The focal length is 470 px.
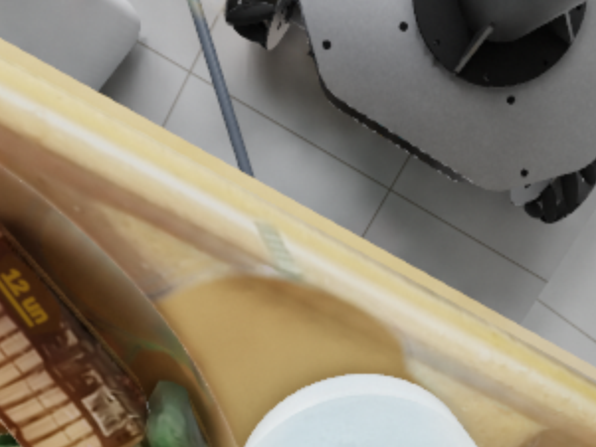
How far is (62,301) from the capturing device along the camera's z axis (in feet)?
1.060

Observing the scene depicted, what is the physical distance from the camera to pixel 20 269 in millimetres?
320

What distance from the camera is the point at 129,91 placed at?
1030 mm

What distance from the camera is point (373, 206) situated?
102.6 centimetres

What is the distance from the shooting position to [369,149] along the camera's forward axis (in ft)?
3.306

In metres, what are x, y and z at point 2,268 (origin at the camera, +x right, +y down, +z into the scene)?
(-0.166, 0.029, 0.320)

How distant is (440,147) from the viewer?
0.681 metres

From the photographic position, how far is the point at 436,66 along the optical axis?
2.181ft

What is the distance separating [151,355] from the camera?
34.4 cm

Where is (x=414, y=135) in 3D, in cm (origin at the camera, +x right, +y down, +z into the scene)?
(18.2, -12.7, 68.2)

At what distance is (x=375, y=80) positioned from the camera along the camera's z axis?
0.675 metres

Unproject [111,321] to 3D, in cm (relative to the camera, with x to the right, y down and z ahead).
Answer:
(-11.8, 6.9, 35.1)
